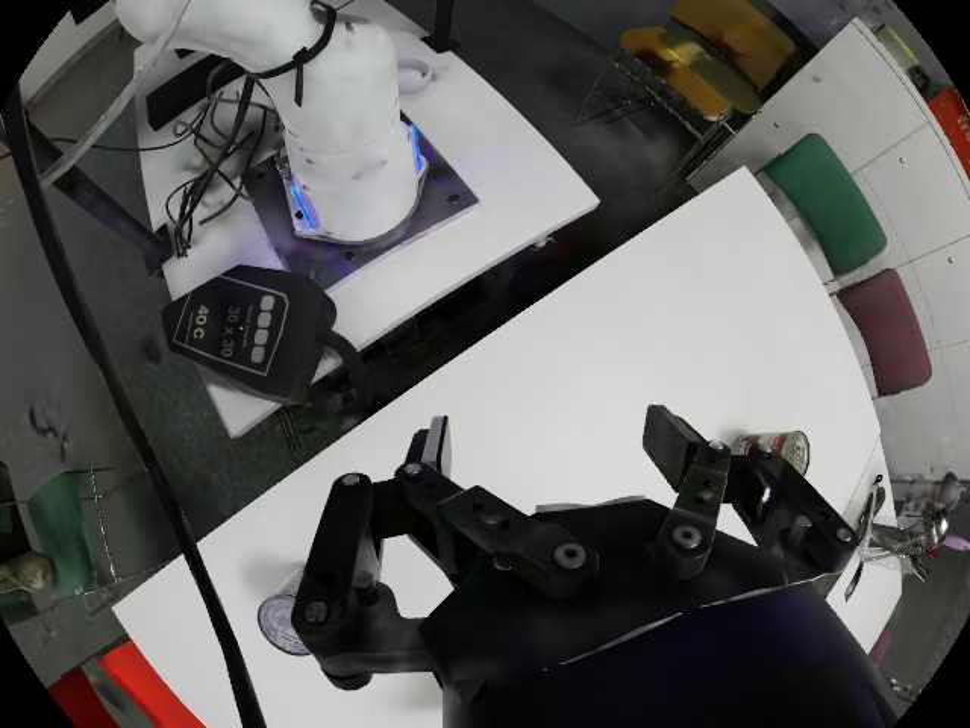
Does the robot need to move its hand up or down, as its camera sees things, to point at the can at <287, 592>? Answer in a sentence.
For the fingers to point right at the can at <287, 592>, the wrist-cam view says move down.

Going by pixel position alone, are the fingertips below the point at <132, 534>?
No.

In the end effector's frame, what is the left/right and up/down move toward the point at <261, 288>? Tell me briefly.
It's 26.4cm left and 4.7cm up.

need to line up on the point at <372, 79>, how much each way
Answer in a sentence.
Aligning the claw with the point at <372, 79> in the tool frame takes 11.0cm left and 21.3cm up.

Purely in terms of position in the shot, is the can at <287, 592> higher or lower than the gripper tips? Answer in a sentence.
The can at <287, 592> is lower in the shot.

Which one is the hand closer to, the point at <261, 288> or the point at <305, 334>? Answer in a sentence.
Comparing distances from the fingertips to the point at <261, 288> and to the point at <305, 334>, the shorter one belongs to the point at <305, 334>.

